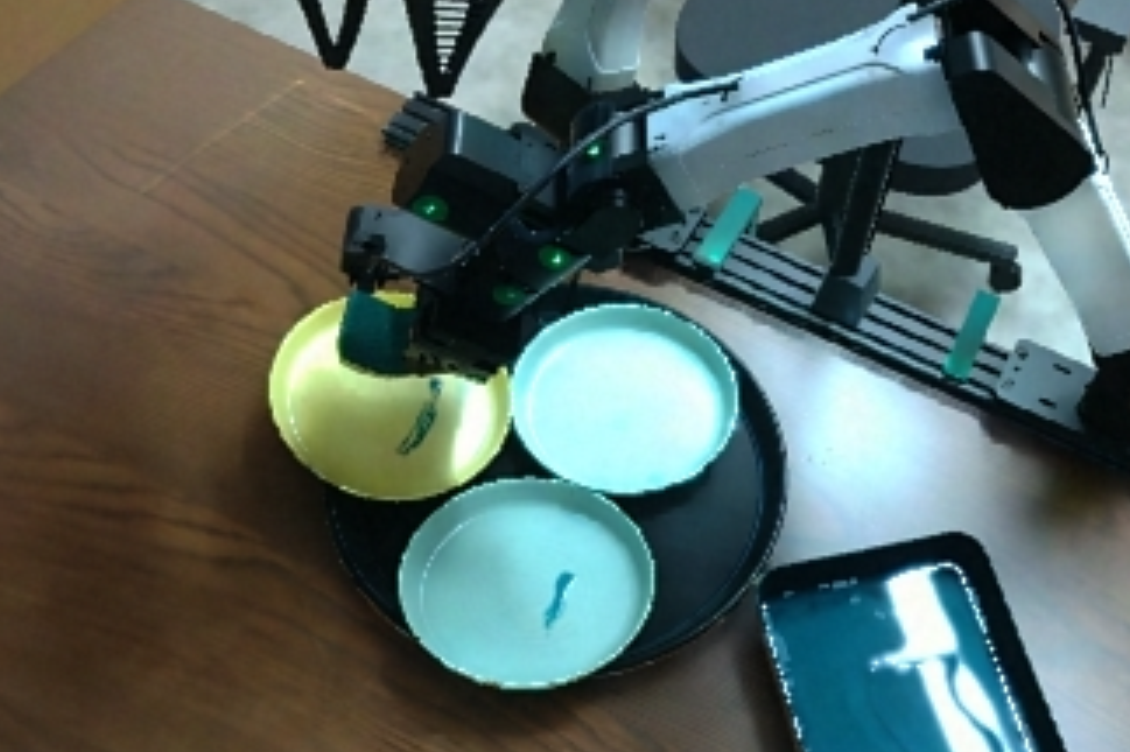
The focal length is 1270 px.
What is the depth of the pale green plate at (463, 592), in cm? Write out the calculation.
Actual size ~ 18.6 cm
Edge pixels: (398, 584), (654, 584)
Size in pixels = 654 - 398 = 256 px
Depth = focal length * actual size / size in pixels = 1270 * 18.6 / 256 = 92.3 cm
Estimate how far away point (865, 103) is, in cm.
72.7
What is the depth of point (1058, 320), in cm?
211.9
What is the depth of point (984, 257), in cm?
206.0
